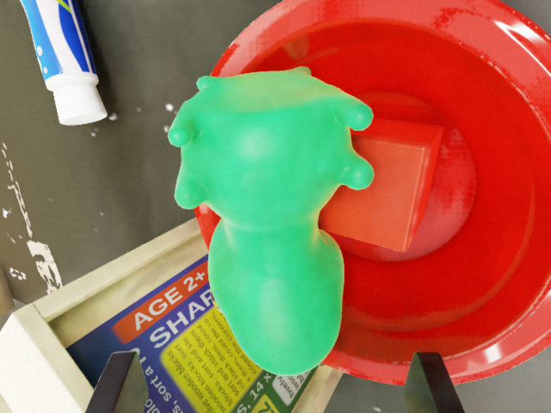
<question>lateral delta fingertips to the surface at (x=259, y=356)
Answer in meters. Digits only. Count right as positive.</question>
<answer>-0.006</answer>
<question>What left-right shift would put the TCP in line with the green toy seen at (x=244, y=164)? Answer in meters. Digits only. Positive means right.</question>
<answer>-0.009</answer>
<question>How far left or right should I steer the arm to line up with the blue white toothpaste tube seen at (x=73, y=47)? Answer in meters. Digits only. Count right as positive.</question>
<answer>-0.132</answer>
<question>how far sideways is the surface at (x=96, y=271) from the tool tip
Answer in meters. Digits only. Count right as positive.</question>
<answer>-0.083</answer>
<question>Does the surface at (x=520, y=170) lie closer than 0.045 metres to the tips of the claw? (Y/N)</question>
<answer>N</answer>
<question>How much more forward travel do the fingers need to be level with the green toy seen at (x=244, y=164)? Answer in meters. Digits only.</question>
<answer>0.015</answer>
